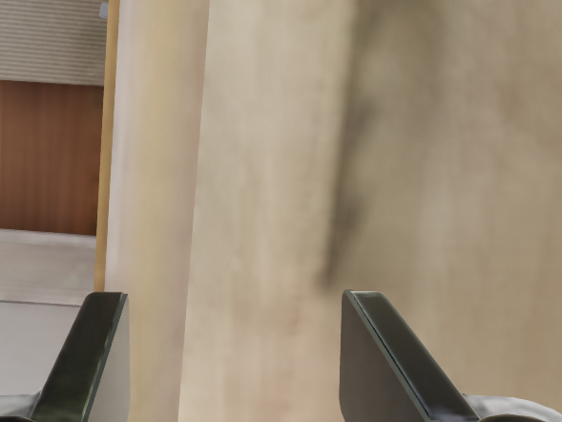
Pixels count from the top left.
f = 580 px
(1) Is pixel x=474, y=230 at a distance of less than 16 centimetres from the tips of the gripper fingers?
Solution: no
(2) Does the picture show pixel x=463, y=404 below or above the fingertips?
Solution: below
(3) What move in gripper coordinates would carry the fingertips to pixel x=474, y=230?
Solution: 13.6 centimetres right, 3.9 centimetres down, 19.6 centimetres forward
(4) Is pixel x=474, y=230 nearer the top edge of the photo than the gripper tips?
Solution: yes
